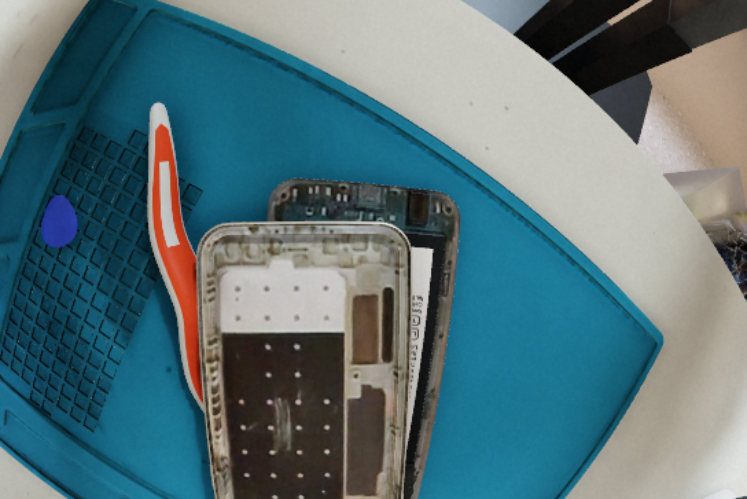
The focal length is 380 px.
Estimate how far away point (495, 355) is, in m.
0.14
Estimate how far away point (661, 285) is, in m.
0.14
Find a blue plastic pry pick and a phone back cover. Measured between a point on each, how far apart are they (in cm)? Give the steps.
Blue plastic pry pick: at (52, 230), depth ≈ 12.8 cm
Phone back cover: at (282, 407), depth ≈ 13.0 cm
Gap across the image ≈ 11.6 cm
Depth gap = 13.0 - 12.8 = 0.2 cm
Straight-line distance = √(gap across the image² + depth gap²) = √(11.6² + 0.2²) = 11.6 cm
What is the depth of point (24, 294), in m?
0.13
